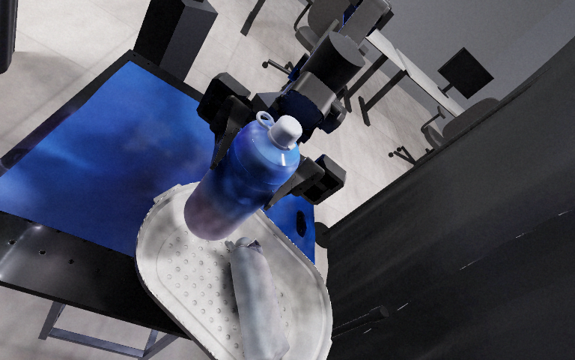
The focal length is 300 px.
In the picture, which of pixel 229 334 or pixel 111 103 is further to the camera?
pixel 111 103

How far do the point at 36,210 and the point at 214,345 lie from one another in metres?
0.272

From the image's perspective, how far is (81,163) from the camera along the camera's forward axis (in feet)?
1.408

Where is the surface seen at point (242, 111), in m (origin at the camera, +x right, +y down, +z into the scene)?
(-0.048, -0.072, 0.320)

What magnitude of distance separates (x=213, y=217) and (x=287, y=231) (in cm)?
27.3

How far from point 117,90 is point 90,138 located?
134mm

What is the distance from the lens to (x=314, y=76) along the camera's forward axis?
0.318 meters

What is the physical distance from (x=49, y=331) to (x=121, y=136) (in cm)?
68.9

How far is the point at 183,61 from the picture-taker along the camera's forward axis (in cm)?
110.8

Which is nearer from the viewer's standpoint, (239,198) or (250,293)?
(239,198)

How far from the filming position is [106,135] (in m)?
0.481

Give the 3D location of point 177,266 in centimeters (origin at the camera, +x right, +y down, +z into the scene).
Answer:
(-15.2, 12.0, 42.1)

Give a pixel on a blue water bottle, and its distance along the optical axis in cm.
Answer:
(210, 217), 35.0 cm

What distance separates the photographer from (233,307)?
435mm

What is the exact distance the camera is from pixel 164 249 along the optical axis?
42.4cm

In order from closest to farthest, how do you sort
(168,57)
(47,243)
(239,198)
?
(239,198)
(47,243)
(168,57)

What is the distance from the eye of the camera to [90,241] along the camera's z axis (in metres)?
0.378

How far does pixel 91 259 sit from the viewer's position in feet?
1.205
